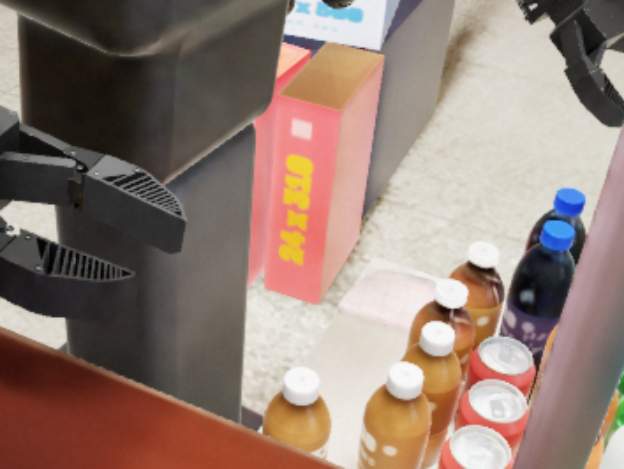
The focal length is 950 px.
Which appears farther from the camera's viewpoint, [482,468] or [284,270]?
[284,270]

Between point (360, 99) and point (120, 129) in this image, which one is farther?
point (360, 99)

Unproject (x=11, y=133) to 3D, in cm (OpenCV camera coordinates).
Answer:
(-15.9, -5.3, 50.3)

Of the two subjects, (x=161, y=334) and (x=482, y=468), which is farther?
(x=161, y=334)

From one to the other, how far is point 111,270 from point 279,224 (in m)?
1.46

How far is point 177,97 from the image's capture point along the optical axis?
765mm

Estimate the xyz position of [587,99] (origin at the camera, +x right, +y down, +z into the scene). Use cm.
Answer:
(28.1, -13.7, 97.1)

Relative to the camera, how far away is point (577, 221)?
98.2 centimetres

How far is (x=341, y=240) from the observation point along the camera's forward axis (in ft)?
6.63

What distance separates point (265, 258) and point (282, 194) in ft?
0.75

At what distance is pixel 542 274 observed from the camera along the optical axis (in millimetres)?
932

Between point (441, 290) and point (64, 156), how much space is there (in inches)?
20.09

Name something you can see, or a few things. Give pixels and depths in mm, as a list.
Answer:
- red carton [332, 203]: 1853 mm

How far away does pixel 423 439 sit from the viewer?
0.86 m

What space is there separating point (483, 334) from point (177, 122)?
434 mm

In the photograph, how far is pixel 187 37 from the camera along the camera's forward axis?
2.370 feet

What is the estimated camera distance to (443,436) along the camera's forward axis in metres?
0.95

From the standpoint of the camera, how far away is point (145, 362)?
0.95 m
